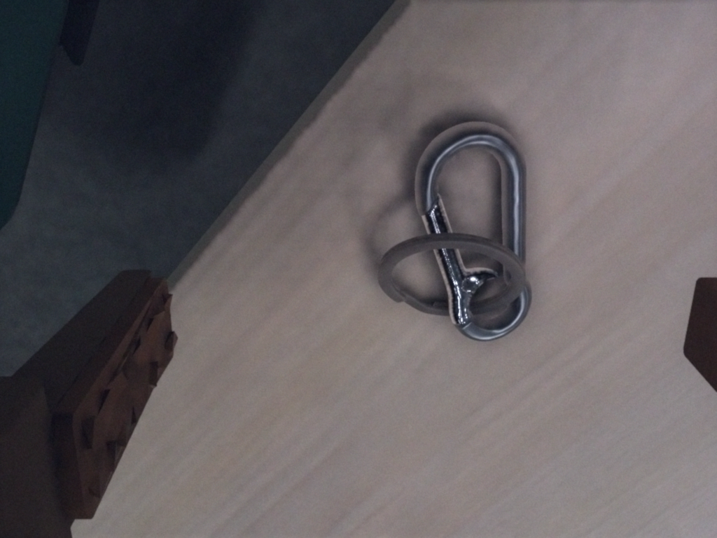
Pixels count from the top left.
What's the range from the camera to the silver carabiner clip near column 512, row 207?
roughly 14.3 cm
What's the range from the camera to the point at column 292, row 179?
roughly 14.6 cm
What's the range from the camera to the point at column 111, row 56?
roughly 75.2 cm
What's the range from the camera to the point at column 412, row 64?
roughly 13.5 cm
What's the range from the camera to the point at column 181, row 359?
roughly 16.8 cm
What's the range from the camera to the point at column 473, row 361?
roughly 16.9 cm
